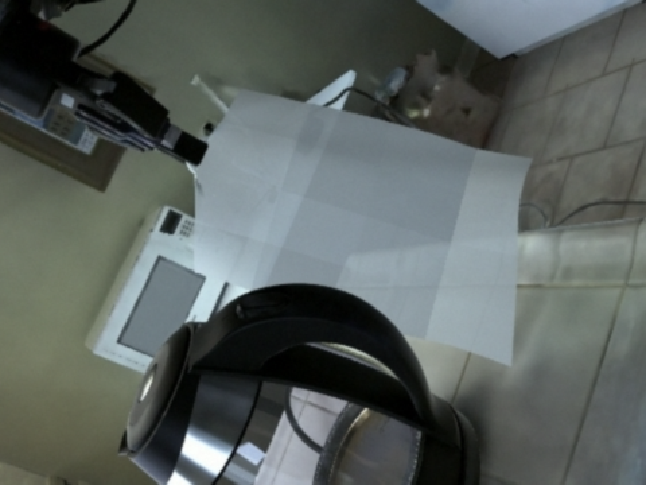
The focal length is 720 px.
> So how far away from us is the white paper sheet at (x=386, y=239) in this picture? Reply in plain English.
I'd say 61.2 cm.
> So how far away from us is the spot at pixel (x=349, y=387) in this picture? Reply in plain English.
49.9 cm or so.
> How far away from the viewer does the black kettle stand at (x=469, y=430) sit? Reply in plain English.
Approximately 55.8 cm.
